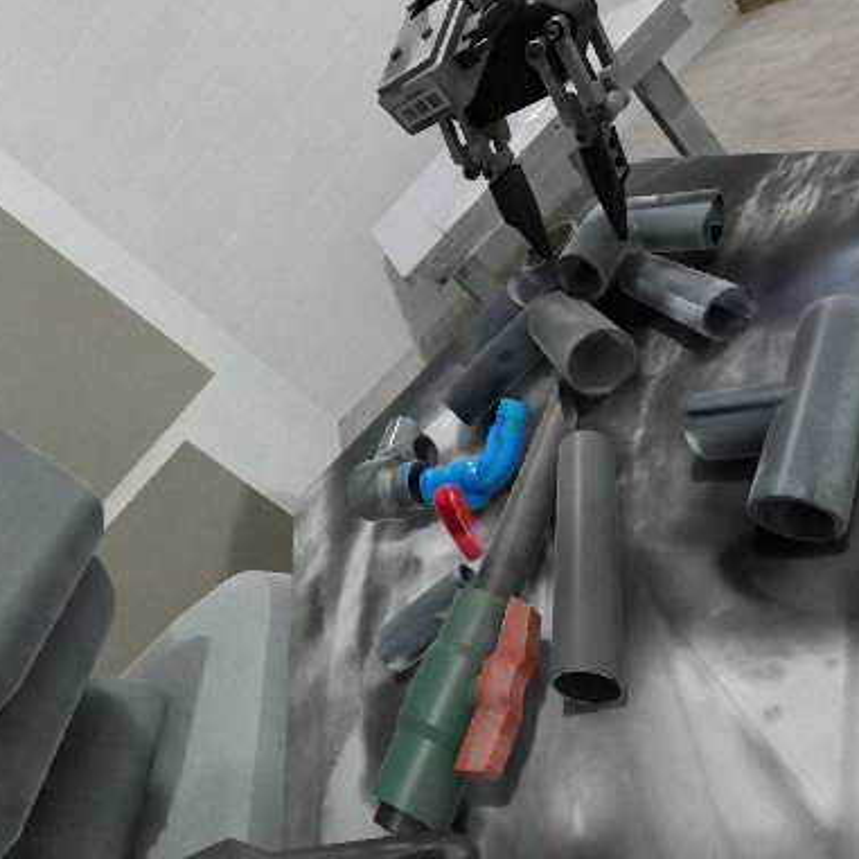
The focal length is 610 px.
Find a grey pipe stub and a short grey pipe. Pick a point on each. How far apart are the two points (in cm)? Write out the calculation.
Grey pipe stub: pixel (587, 361), depth ≈ 38.2 cm
Short grey pipe: pixel (600, 648), depth ≈ 22.1 cm
Difference across the image ≈ 13.0 cm
Depth difference = 38.2 - 22.1 = 16.1 cm
Total distance = √(difference across the image² + depth difference²) = √(13.0² + 16.1²) = 20.7 cm
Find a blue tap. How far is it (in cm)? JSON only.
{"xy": [393, 494], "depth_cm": 40.4}
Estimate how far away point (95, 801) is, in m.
0.44
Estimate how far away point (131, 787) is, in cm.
45.9
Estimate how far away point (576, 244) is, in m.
0.36
